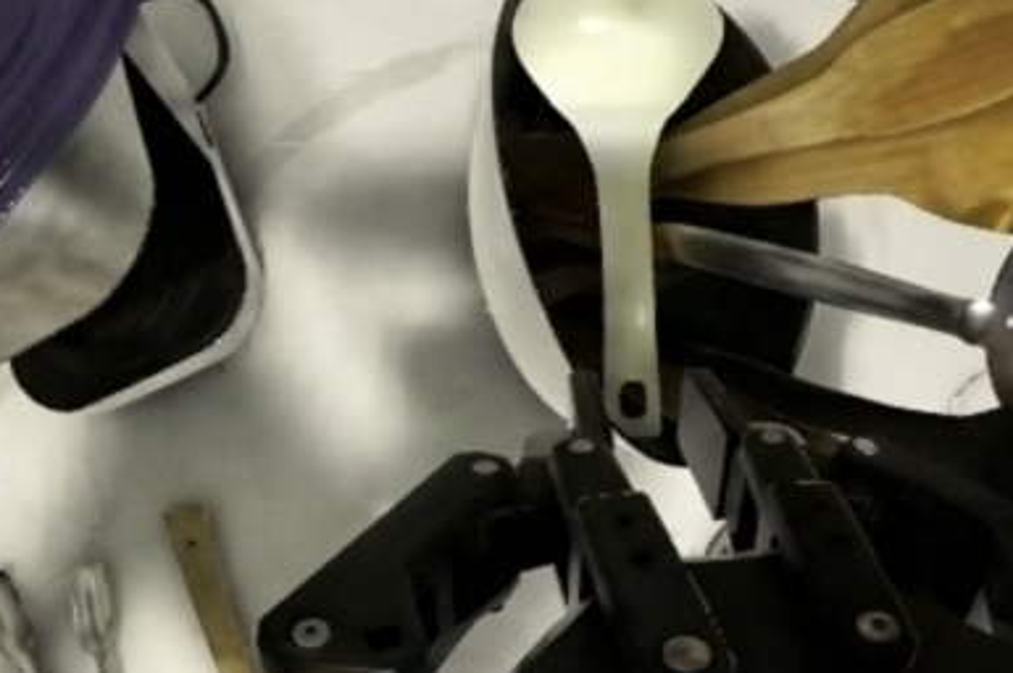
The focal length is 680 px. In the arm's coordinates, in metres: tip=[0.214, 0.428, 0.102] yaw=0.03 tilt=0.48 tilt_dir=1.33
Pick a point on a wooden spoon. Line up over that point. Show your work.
Wooden spoon: pixel (938, 59)
Spot straight below the gripper: (519, 407)
Gap right in the picture ≈ 0.101 m
Gap up in the picture ≈ 0.101 m
Picture right, in the arm's axes = (cos(yaw), sin(yaw)) = (cos(0.03), sin(0.03)) = (1.000, 0.030)
Picture up, in the arm's axes = (-sin(yaw), cos(yaw)) = (-0.030, 1.000)
Move = gap right × picture right + gap up × picture up = 0.101 × (1.000, 0.030) + 0.101 × (-0.030, 1.000) = (0.098, 0.104) m
Target = tip + move = (0.214, 0.428) + (0.098, 0.104) = (0.312, 0.532) m
Length of the move = √(0.098² + 0.104²) = 0.143 m
Lined up before moving (within 0.02 m)? 0.143 ≥ 0.02, so no
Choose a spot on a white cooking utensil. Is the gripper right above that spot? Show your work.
White cooking utensil: pixel (627, 51)
Spot straight below the gripper: (519, 407)
Gap right in the picture ≈ 0.030 m
Gap up in the picture ≈ 0.144 m
Picture right, in the arm's axes = (cos(yaw), sin(yaw)) = (cos(0.03), sin(0.03)) = (1.000, 0.030)
Picture up, in the arm's axes = (-sin(yaw), cos(yaw)) = (-0.030, 1.000)
Move = gap right × picture right + gap up × picture up = 0.030 × (1.000, 0.030) + 0.144 × (-0.030, 1.000) = (0.026, 0.145) m
Target = tip + move = (0.214, 0.428) + (0.026, 0.145) = (0.240, 0.573) m
Length of the move = √(0.026² + 0.145²) = 0.147 m
Lined up (within 0.02 m)? 0.147 ≥ 0.02, so no
